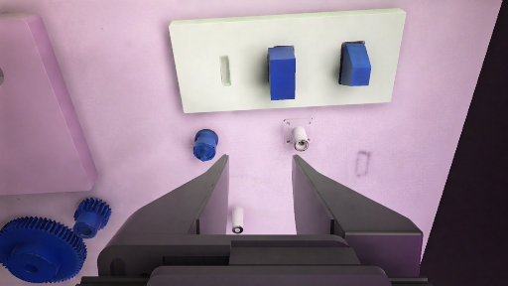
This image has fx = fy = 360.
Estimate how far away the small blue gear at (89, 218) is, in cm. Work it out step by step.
Real size ~ 2.2 cm
Opposite edges: (75, 211), (105, 226)
Size in pixels = sqrt((105 - 75)**2 + (226 - 211)**2) = 34 px
Distance from the camera = focal length * real size / size in pixels = 360 * 2.2 / 34 = 23.3 cm
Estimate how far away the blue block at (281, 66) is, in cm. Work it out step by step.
Real size ~ 2.7 cm
Opposite edges: (281, 46), (281, 100)
Size in pixels = 100 - 46 = 54 px
Distance from the camera = focal length * real size / size in pixels = 360 * 2.7 / 54 = 18.0 cm
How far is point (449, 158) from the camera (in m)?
0.234
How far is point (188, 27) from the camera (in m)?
0.176
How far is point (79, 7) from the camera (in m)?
0.178
